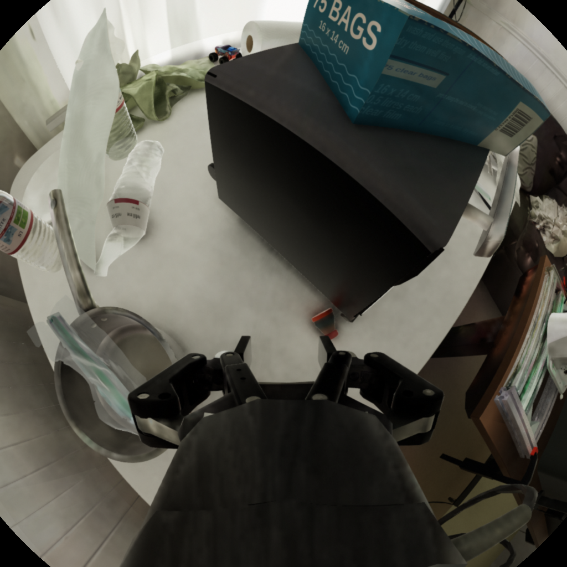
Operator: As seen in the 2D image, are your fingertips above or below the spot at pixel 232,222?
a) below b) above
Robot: a
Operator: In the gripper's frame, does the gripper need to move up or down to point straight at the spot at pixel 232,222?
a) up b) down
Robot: a
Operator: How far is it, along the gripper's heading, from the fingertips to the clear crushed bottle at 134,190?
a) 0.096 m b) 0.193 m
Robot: a
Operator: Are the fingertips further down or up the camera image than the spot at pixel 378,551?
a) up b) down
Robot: a
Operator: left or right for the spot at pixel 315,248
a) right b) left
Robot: a
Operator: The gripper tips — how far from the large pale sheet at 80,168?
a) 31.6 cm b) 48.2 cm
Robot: a
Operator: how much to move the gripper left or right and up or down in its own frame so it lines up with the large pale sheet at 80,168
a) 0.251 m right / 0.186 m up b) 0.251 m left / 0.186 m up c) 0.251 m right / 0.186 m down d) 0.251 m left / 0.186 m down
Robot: b
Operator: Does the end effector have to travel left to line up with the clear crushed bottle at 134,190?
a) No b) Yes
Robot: b
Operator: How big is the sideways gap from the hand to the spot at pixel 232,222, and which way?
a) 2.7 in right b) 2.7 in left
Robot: b
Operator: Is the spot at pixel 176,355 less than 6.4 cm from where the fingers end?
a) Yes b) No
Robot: b
